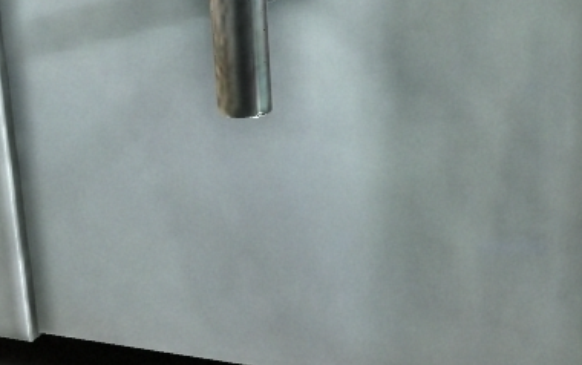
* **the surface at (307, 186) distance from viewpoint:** 27.7cm
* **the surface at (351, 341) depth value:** 28.6cm
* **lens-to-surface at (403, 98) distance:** 26.1cm
